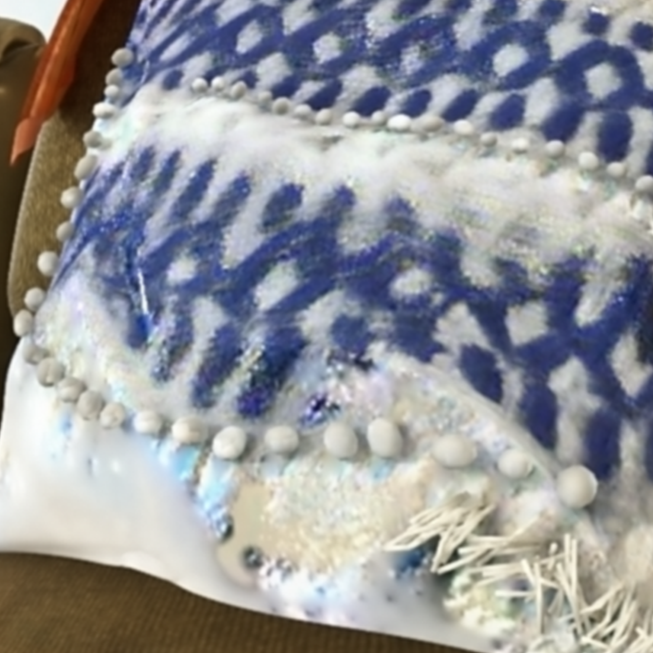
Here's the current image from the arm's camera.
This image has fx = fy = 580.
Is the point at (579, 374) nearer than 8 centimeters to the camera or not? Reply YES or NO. NO.
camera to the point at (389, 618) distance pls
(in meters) It's about 0.146 meters away.
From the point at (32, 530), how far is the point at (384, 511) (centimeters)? I'd say 19.6 centimeters.
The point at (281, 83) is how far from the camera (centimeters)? That's 26.5 centimeters.
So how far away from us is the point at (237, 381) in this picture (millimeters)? About 192 millimeters.
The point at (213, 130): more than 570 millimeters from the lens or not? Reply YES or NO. NO.
